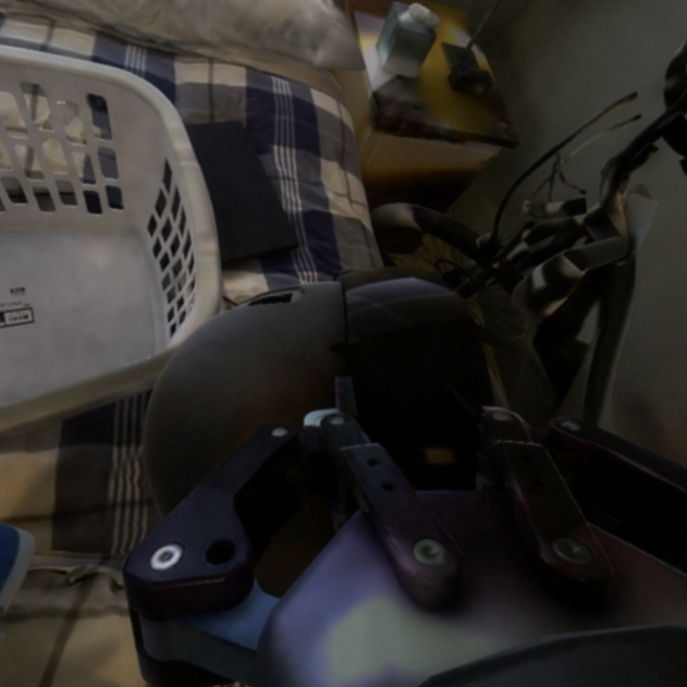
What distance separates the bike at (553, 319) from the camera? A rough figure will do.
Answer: The depth is 84cm.
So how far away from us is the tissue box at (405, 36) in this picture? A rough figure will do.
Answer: I'd estimate 95cm.
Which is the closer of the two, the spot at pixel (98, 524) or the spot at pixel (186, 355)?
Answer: The nearer one is the spot at pixel (186, 355).
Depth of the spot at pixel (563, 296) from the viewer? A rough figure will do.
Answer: Roughly 47cm from the viewpoint.
